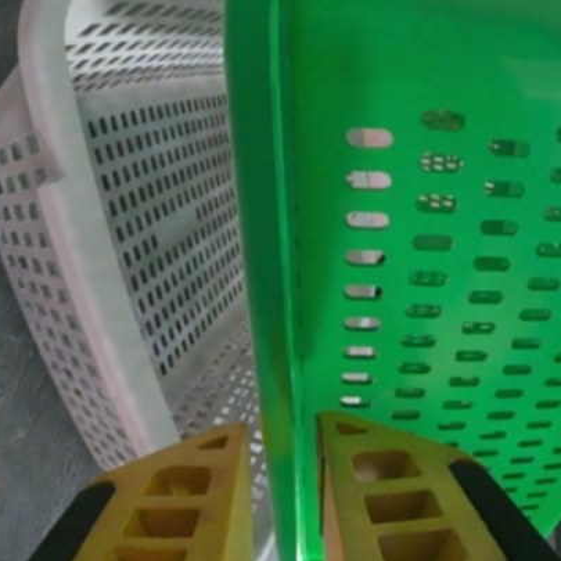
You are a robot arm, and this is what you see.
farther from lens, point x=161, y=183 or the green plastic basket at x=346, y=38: point x=161, y=183
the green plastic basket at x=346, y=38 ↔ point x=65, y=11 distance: 71mm
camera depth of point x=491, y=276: 79mm
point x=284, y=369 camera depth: 75mm
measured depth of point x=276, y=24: 50mm
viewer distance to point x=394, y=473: 73mm
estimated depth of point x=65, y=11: 86mm
